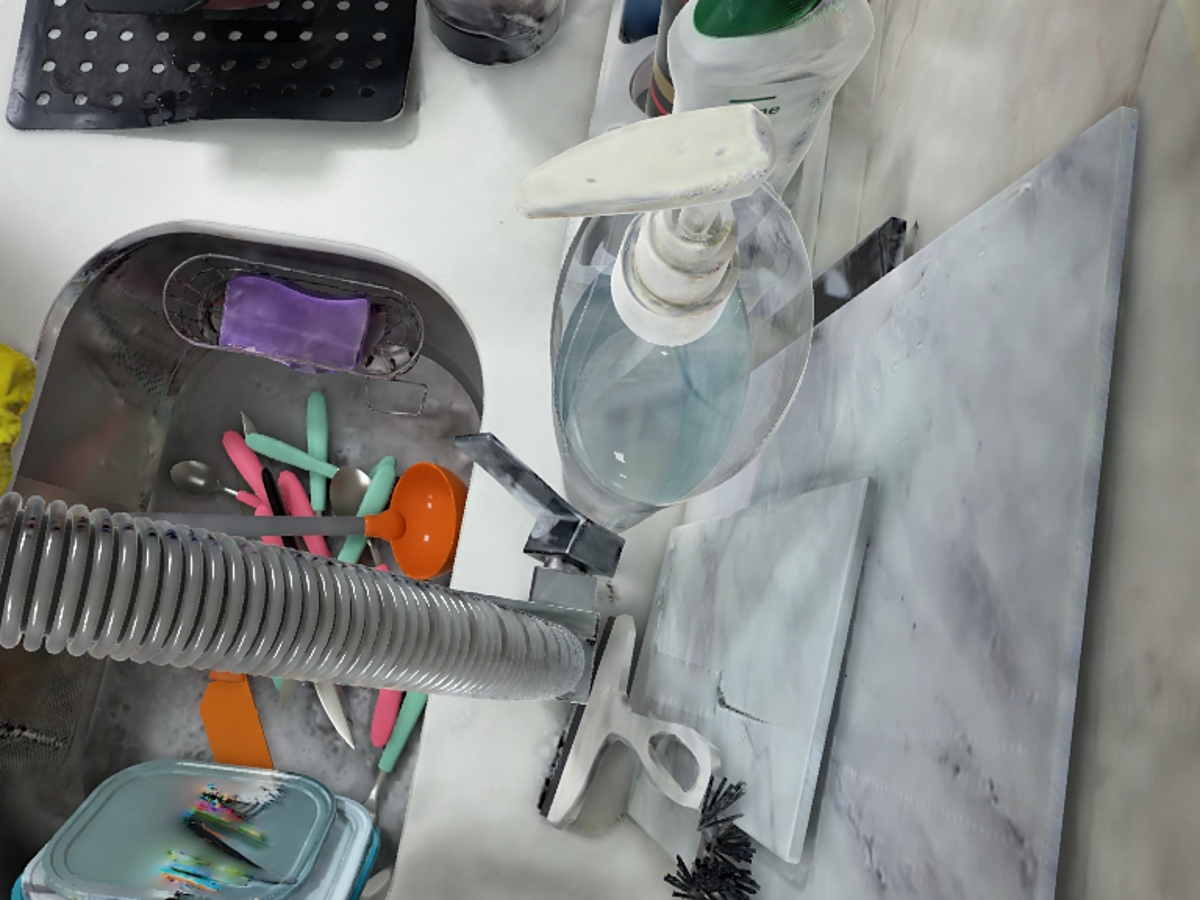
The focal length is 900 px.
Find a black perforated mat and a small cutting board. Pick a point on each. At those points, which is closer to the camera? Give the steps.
Black perforated mat: at (360, 47), depth ≈ 66.4 cm
Small cutting board: at (741, 571), depth ≈ 43.5 cm
Compare the depths: 43.5 < 66.4
Closer to the camera: small cutting board
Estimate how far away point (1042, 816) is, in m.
0.21
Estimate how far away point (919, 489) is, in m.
0.30
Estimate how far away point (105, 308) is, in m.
0.69
